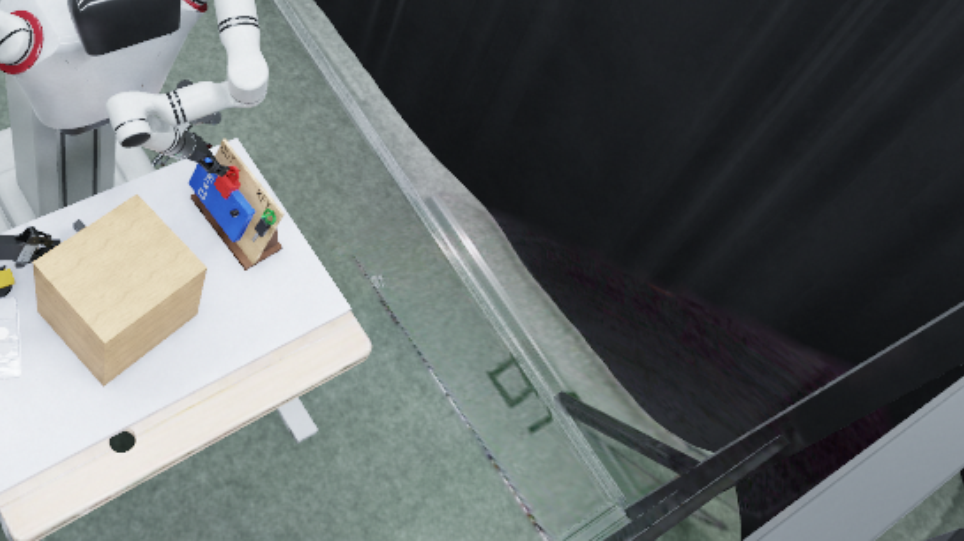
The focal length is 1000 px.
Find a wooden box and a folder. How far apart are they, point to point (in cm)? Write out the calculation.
Wooden box: pixel (82, 287), depth ≈ 183.5 cm
Folder: pixel (236, 209), depth ≈ 211.1 cm
Gap in the image plane ≈ 27.5 cm
Depth gap = 211.1 − 183.5 = 27.6 cm
Straight-line distance = √(gap in the image plane² + depth gap²) = √(27.5² + 27.6²) = 39.0 cm
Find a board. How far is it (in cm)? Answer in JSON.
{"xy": [260, 251], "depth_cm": 214.4}
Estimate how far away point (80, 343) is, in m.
1.909
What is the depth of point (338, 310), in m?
2.177
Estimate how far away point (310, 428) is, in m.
2.628
